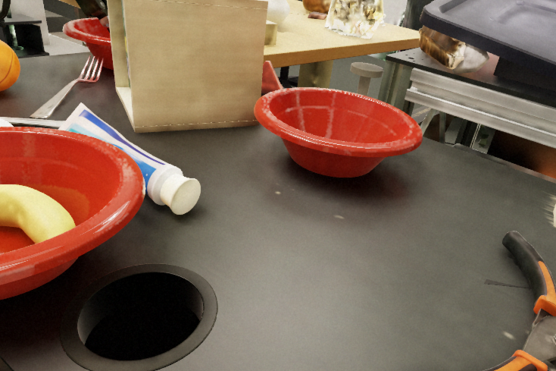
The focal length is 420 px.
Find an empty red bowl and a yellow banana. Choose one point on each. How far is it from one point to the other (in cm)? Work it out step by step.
Empty red bowl: pixel (363, 130), depth ≈ 49.8 cm
Yellow banana: pixel (42, 219), depth ≈ 26.4 cm
Offset across the image ≈ 24.9 cm
Depth offset = 49.8 - 26.4 = 23.4 cm
Distance = √(offset across the image² + depth offset²) = √(24.9² + 23.4²) = 34.2 cm
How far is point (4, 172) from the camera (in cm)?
30.4
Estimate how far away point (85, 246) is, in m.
0.216
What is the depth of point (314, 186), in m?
0.407
